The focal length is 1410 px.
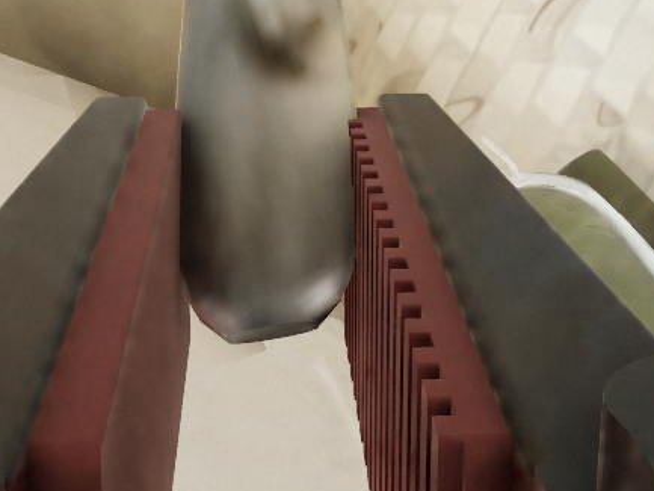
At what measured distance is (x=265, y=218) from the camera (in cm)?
11.4

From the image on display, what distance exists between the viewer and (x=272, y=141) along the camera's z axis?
118 mm

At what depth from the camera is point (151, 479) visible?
0.082 meters

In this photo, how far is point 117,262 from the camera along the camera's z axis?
0.081m

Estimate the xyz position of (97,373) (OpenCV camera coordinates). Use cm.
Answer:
(-1.1, 0.6, 6.5)

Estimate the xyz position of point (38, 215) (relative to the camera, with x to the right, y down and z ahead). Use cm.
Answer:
(-1.8, -0.2, 8.7)

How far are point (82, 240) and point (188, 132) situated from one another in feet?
0.133

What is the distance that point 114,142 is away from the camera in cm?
10.6

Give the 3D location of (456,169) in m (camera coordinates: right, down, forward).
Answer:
(0.009, -0.005, 0.098)

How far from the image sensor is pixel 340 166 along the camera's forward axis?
0.115m

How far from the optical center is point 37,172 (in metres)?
0.097

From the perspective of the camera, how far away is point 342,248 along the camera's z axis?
0.364 feet

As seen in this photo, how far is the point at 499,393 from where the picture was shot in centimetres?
6.2
